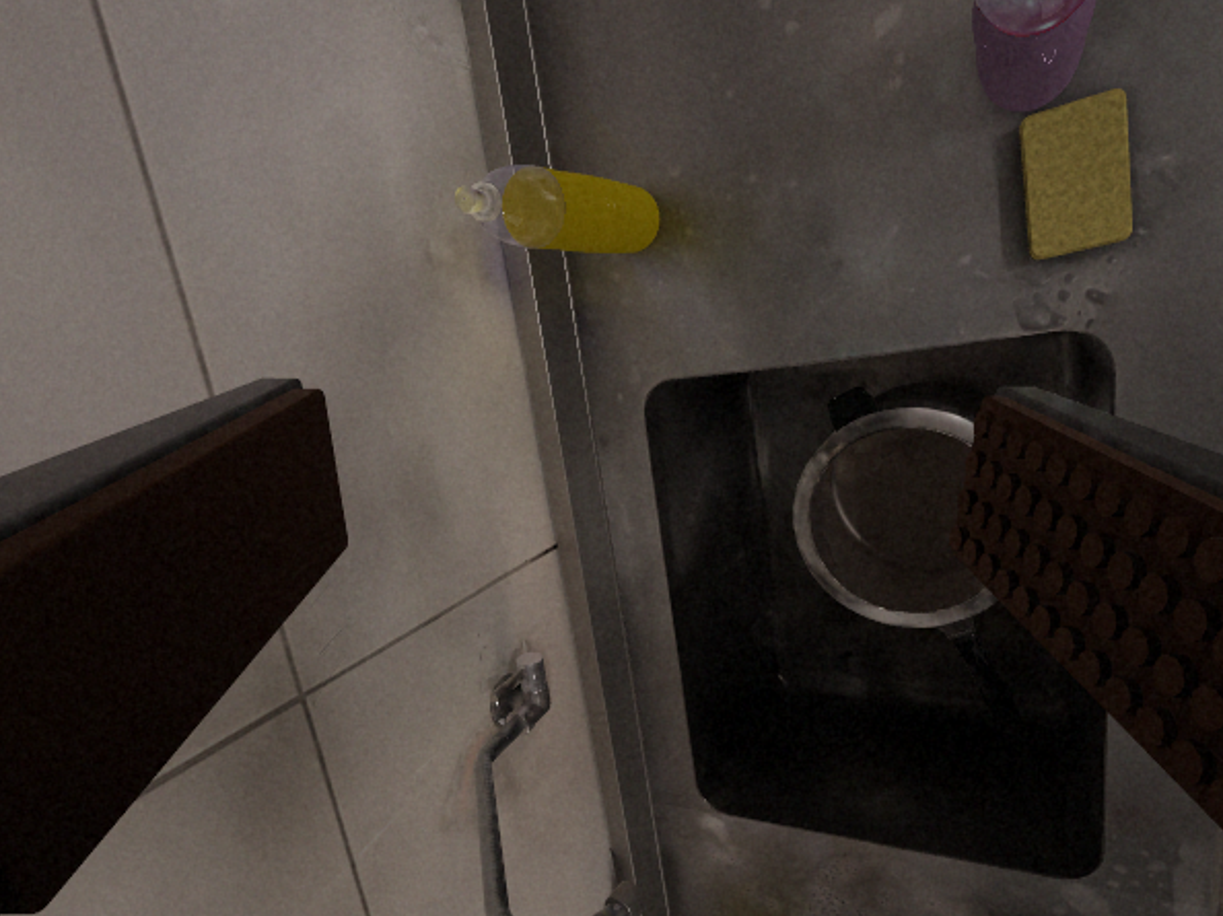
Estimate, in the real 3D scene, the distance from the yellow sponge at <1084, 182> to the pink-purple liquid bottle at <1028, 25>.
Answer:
17.5 centimetres
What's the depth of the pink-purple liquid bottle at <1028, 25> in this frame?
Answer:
36.0 centimetres
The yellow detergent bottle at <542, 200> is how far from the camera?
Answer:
48.8 centimetres
